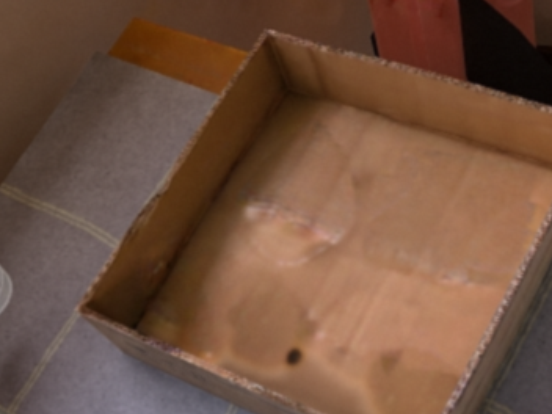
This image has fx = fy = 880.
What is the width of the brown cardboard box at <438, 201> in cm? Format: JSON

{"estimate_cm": 25.9}

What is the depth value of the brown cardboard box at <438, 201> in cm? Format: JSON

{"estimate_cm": 61.3}

